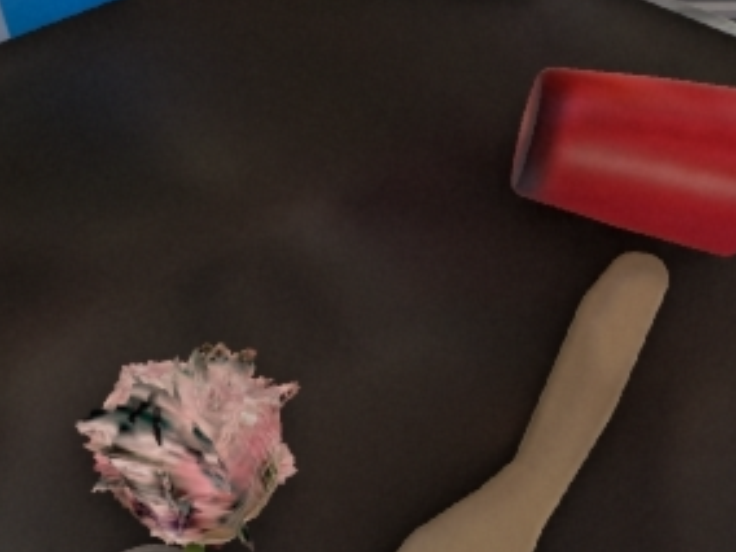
Q1. Am I right that the pink artificial flower located at (203, 418) is closer to the camera than the red cup located at (641, 182), or not? Yes or no?
A1. yes

Q2. Am I right that point (40, 436) is closer to the camera than point (60, 200), or not? Yes or no?
A2. yes

Q3. Am I right that point (511, 125) is closer to the camera than point (6, 428), or not? Yes or no?
A3. no

Q4. Am I right that point (47, 208) is closer to the camera than point (462, 60), or not? Yes or no?
A4. yes

Q5. Measure point (462, 60) to the pink artificial flower located at (203, 418), straight line. Measure in centimeters. No need to be exact. Leave out the unit.
A5. 26

Q6. Report the depth value at point (206, 542). Measure in centimeters. No need to be exact. Leave out the unit.
A6. 28

